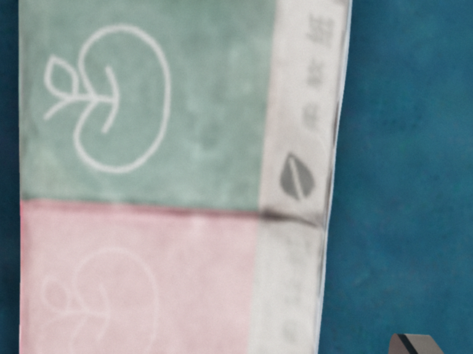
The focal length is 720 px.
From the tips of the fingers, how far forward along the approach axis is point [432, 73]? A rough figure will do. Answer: approximately 7 centimeters
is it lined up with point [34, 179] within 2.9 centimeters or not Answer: no
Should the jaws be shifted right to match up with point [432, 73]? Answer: yes
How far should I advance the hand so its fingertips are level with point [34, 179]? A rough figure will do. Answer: approximately 2 centimeters
